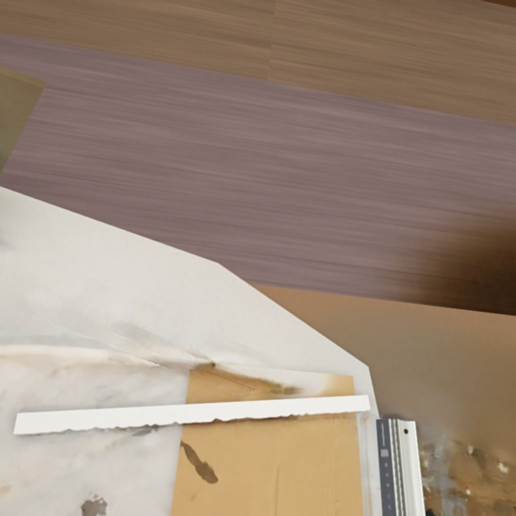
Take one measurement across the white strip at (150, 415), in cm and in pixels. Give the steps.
Real size ≈ 35.3 cm
Opposite edges: (15, 424), (369, 402)
Size in pixels = √((369 − 15)² + (424 − 402)²) = 355 px
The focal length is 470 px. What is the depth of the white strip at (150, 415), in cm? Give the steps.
Depth = focal length × real size / size in pixels = 470 × 35.3 / 355 = 46.7 cm
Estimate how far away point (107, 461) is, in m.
0.444
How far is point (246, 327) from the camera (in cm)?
54.0
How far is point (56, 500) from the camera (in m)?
0.421
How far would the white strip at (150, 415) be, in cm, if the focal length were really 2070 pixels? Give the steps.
Depth = focal length × real size / size in pixels = 2070 × 35.3 / 355 = 205.8 cm
